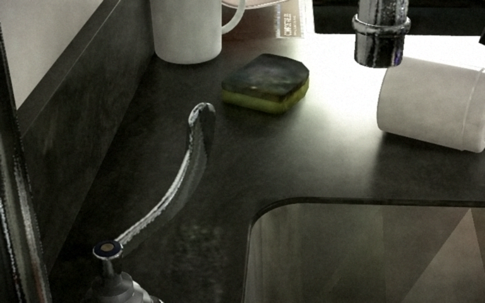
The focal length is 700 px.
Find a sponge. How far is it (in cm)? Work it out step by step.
Position in the image: (276, 83)
Edge pixels: (231, 73), (306, 92)
Apparent size = √((306 - 231)² + (92 - 73)²) = 77 px
Real size ≈ 7.5 cm
Depth = focal length × real size / apparent size = 700 × 7.5 / 77 = 68.2 cm
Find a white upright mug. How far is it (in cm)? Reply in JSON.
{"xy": [185, 19], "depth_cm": 72.4}
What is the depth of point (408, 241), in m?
0.536
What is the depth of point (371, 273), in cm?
55.2
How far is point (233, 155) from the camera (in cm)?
58.1
